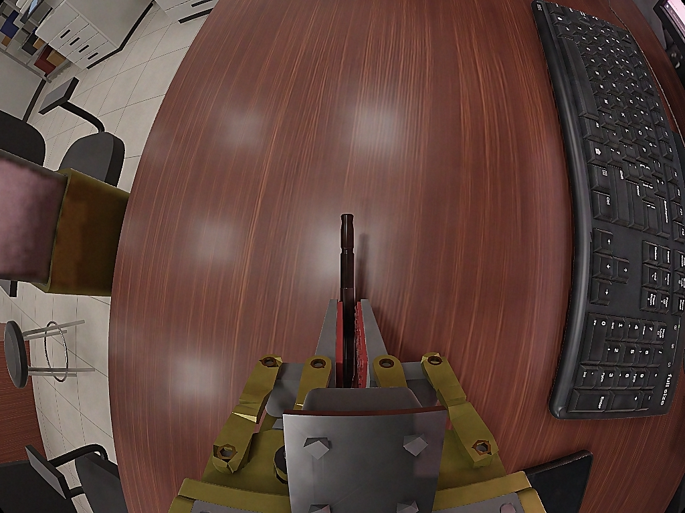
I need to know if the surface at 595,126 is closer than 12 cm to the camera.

nope

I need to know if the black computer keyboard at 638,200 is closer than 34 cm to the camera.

yep

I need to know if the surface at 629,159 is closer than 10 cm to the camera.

nope

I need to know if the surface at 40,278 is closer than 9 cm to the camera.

nope

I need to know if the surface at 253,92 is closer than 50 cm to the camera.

yep

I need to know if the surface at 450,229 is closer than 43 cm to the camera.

yep

